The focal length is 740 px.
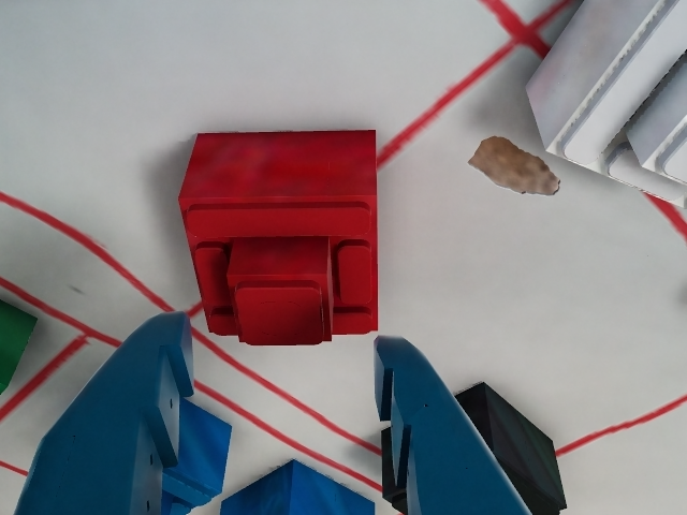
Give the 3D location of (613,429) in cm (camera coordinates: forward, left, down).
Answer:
(19.2, -6.9, 4.4)

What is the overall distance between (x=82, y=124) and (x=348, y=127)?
48mm

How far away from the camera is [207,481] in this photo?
6.98 inches

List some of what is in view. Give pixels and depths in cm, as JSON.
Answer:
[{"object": "red block", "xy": [294, 197], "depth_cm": 11.8}]

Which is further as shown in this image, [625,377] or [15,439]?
[15,439]

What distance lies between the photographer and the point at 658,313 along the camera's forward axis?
0.163 m

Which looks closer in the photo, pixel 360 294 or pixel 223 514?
pixel 360 294

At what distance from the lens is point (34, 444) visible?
0.202 m

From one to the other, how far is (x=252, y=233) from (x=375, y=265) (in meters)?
0.022

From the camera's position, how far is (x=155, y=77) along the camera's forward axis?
127 millimetres

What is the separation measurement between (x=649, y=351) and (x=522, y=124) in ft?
0.234

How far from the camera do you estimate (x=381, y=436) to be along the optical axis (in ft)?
0.628

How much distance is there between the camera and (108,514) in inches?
3.03

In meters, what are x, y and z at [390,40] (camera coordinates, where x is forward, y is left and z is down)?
(0.121, -0.008, -0.035)

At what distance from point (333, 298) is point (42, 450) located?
61mm

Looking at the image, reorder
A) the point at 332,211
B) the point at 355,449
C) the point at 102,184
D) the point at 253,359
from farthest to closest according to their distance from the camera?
the point at 355,449, the point at 253,359, the point at 102,184, the point at 332,211

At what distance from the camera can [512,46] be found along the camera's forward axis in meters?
0.122

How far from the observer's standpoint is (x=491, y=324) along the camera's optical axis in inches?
6.54
